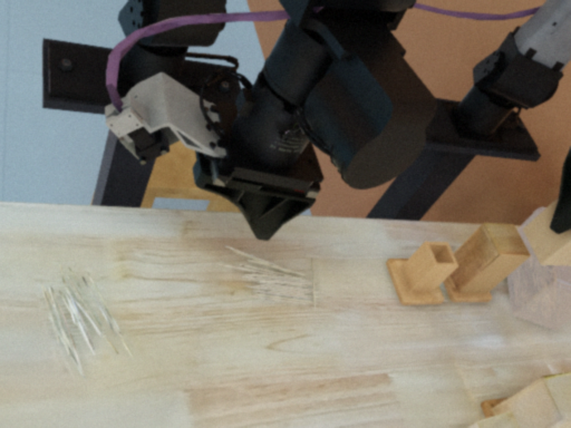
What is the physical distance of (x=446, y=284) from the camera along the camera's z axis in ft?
2.321

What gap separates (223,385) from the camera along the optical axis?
0.540 meters

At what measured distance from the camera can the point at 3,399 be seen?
46.8 cm

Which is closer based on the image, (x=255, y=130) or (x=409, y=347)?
(x=255, y=130)

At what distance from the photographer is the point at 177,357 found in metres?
0.540

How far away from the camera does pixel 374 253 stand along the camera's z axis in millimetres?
703

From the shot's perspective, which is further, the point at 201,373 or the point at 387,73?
the point at 201,373

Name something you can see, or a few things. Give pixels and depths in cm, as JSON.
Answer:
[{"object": "wooden holder", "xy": [437, 264], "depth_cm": 64.2}]

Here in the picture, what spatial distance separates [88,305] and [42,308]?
0.037 meters

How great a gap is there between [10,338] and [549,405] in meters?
0.461

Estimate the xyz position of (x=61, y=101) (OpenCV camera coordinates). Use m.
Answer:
(-0.230, -0.115, 0.647)

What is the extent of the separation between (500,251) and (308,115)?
0.334 m

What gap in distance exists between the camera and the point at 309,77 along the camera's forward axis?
41.7cm

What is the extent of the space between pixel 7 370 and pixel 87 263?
4.59 inches

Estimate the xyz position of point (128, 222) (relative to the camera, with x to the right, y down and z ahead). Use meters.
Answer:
(-0.151, 0.008, 0.607)

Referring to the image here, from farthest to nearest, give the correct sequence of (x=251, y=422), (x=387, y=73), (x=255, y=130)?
(x=251, y=422) → (x=255, y=130) → (x=387, y=73)

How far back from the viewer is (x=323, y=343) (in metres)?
0.604

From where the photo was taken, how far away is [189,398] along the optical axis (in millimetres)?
522
